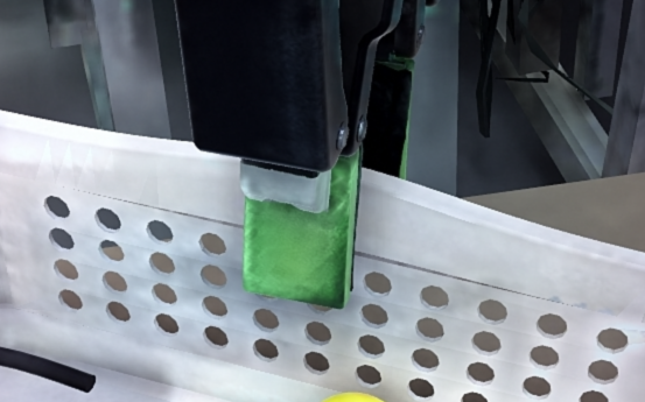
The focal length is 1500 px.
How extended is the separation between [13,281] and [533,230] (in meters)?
0.140

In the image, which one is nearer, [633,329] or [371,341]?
[633,329]

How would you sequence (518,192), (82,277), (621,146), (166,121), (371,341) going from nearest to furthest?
1. (82,277)
2. (371,341)
3. (518,192)
4. (166,121)
5. (621,146)

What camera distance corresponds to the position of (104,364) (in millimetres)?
394

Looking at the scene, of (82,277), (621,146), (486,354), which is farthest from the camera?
(621,146)

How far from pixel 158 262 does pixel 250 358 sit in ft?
0.216

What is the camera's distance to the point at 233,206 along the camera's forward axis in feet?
1.159

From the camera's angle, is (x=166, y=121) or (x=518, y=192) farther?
(x=166, y=121)

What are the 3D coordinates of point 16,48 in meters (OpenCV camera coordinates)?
(-0.439, -0.220, 2.152)

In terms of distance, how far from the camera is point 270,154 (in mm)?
284

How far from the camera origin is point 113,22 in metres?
1.315

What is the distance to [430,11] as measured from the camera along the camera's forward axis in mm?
1386

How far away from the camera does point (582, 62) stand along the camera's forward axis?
5.642 ft

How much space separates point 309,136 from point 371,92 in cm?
7.8

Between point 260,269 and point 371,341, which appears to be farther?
point 371,341

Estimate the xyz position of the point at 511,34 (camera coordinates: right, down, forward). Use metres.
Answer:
(0.225, -0.199, 1.793)

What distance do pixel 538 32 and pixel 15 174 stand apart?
1.458 metres

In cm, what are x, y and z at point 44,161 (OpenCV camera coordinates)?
(-6.8, -1.0, 36.5)

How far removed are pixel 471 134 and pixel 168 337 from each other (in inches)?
64.75

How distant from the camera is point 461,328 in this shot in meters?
0.351

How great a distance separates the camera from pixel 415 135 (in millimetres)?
1474

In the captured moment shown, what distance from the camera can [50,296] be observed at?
0.389 m

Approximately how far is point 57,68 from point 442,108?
0.823 metres
